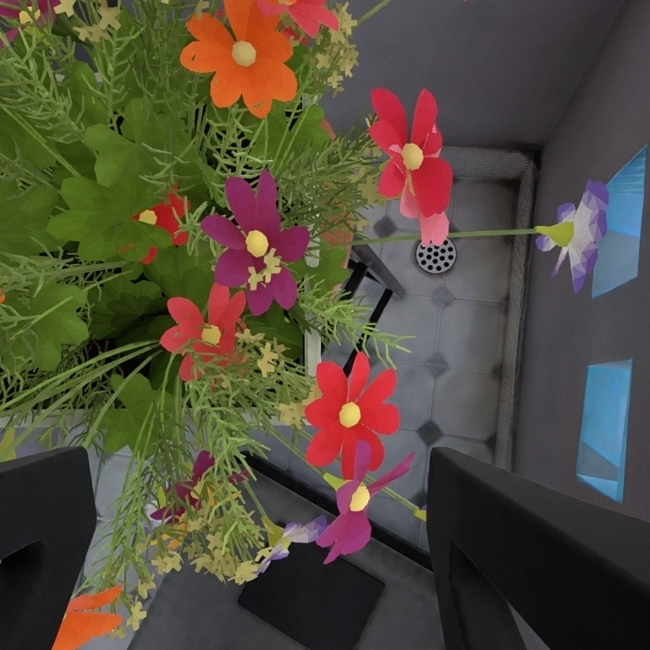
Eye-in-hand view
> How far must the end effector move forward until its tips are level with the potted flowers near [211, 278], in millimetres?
That'd be 153 mm.
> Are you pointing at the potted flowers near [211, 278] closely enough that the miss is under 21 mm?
Nope.
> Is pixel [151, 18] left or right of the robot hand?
left
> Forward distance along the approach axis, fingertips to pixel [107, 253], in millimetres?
122 mm in the pointing direction.
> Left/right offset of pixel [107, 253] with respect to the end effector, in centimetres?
Estimate: 6.9 cm left.
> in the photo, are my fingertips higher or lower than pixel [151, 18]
The fingertips are lower in the photo.
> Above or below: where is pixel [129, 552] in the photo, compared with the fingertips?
Pixel [129, 552] appears below the fingertips in the photo.
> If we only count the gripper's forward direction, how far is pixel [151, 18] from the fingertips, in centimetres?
10.4 cm from the fingertips.
